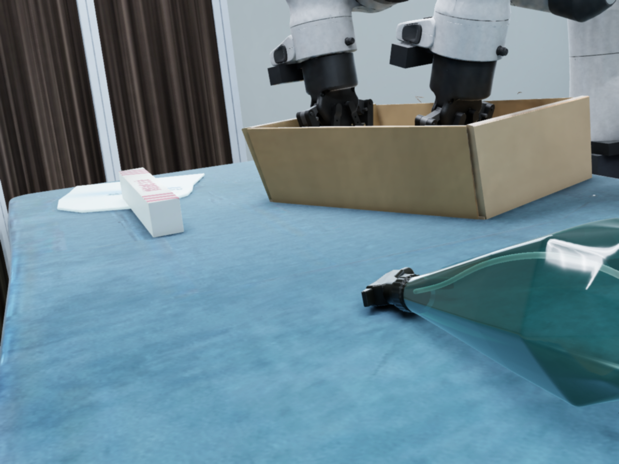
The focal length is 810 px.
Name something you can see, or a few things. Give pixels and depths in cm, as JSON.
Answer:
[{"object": "flat white bag", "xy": [99, 198], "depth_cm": 135.2}, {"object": "green spray bottle", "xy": [531, 329], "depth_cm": 42.6}, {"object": "cardboard box", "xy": [521, 143], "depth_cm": 94.6}]

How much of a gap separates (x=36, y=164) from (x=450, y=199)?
3.308 feet

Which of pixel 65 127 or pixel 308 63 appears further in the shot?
pixel 65 127

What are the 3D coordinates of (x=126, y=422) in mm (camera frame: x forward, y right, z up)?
(495, -112, -117)

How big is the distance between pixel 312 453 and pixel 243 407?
0.079m

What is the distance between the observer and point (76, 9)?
1795mm

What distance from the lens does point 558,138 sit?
101.0 cm

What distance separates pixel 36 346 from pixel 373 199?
0.497 metres

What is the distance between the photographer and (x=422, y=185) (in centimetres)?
95.7

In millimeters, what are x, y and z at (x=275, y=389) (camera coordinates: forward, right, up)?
(519, -22, -101)

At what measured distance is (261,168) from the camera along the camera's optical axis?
1.157 metres

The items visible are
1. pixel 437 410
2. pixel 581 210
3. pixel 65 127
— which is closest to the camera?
pixel 437 410

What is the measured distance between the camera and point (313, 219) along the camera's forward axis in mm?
1022

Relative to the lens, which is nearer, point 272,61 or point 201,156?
point 272,61

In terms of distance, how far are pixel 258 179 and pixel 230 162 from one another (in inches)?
33.81

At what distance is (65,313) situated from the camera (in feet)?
2.412

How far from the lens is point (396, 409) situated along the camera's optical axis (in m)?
0.471

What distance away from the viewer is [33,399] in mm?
545
